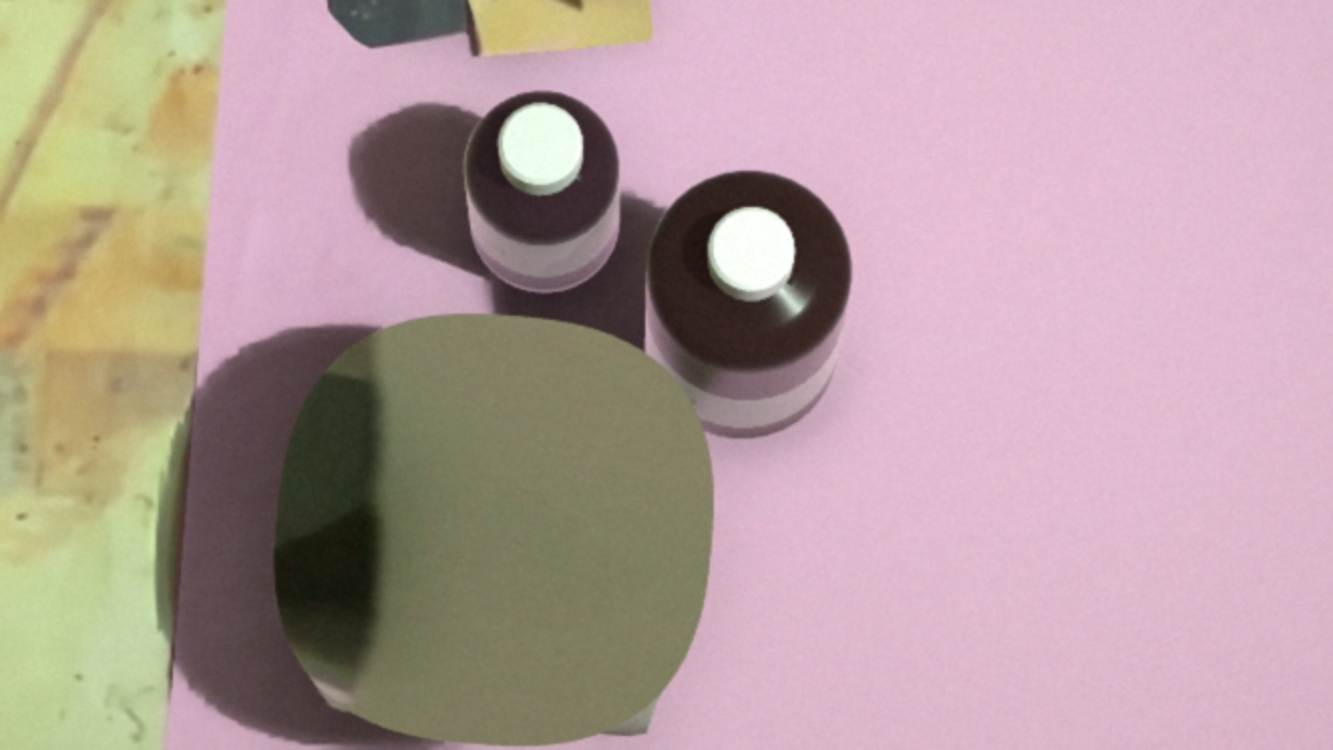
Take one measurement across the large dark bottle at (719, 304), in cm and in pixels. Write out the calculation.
Actual size ≈ 4.5 cm
Edges: (645, 304), (848, 304)
Size in the image = 848 − 645 = 203 px
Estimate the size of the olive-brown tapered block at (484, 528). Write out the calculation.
Actual size ≈ 9.7 cm
Edges: (277, 511), (711, 548)
Size in the image = √((711 − 277)² + (548 − 511)²) = 436 px
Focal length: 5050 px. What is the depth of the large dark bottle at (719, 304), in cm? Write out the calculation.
Depth = focal length × actual size / size in the image = 5050 × 4.5 / 203 = 111.9 cm
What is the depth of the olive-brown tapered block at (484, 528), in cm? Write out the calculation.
Depth = focal length × actual size / size in the image = 5050 × 9.7 / 436 = 112.4 cm
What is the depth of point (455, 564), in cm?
112.3
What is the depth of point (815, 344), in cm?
112.2
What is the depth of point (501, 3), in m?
1.215
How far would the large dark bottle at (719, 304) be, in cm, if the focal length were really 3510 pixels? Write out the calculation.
Depth = focal length × actual size / size in the image = 3510 × 4.5 / 203 = 77.8 cm
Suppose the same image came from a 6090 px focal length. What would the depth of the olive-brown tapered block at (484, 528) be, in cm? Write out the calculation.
Depth = focal length × actual size / size in the image = 6090 × 9.7 / 436 = 135.5 cm
